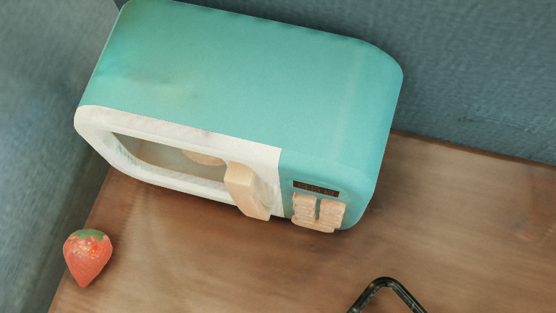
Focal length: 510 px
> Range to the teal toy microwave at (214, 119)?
Estimated at 33.0 cm.
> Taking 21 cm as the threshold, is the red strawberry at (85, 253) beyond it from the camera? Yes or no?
Yes.
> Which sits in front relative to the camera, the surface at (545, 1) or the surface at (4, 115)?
Closer: the surface at (545, 1)
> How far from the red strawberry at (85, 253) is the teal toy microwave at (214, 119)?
That's roughly 18.1 cm.
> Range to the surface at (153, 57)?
Roughly 34.8 cm from the viewpoint.
